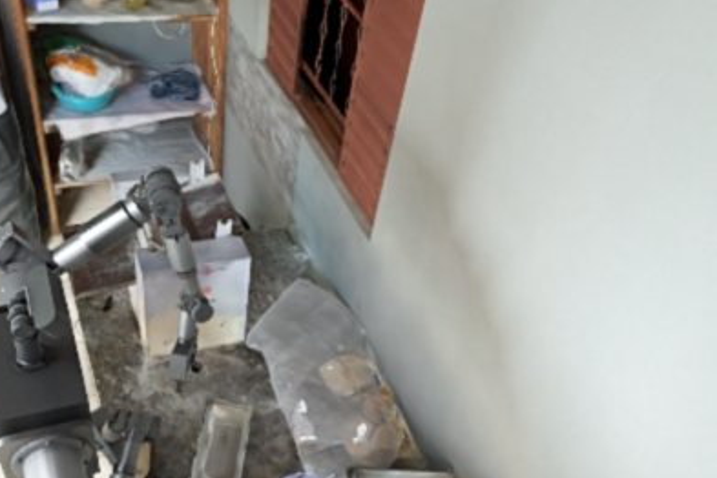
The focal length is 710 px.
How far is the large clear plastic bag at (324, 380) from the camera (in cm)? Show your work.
Physical span ≈ 29.9 cm
Edge pixels: (277, 403), (366, 362)
Span in pixels = √((366 − 277)² + (403 − 362)²) = 98 px
Depth = focal length × physical span / span in pixels = 710 × 29.9 / 98 = 216.6 cm
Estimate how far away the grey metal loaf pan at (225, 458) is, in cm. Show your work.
Physical span ≈ 13.3 cm
Edge pixels: (197, 444), (244, 453)
Span in pixels = √((244 − 197)² + (453 − 444)²) = 48 px
Depth = focal length × physical span / span in pixels = 710 × 13.3 / 48 = 196.7 cm
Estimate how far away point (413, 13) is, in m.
1.84
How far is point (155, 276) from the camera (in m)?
1.95
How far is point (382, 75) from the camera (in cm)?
205.0
